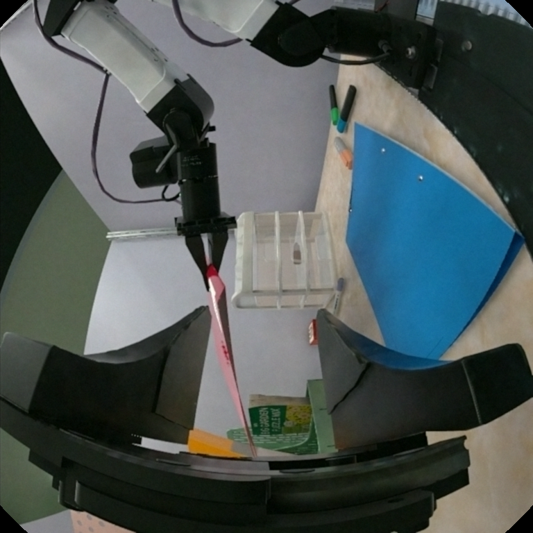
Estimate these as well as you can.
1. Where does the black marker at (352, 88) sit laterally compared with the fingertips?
Probably 14.7 centimeters to the right.
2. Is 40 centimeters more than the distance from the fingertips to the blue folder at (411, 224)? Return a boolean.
True
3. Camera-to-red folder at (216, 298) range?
Maybe 20.5 centimeters.
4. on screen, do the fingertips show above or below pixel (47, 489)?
In the shot, the fingertips are above pixel (47, 489).
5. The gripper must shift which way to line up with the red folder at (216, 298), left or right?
The red folder at (216, 298)? left.
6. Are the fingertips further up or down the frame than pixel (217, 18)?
The fingertips are further down in the frame.
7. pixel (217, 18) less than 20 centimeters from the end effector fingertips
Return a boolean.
False
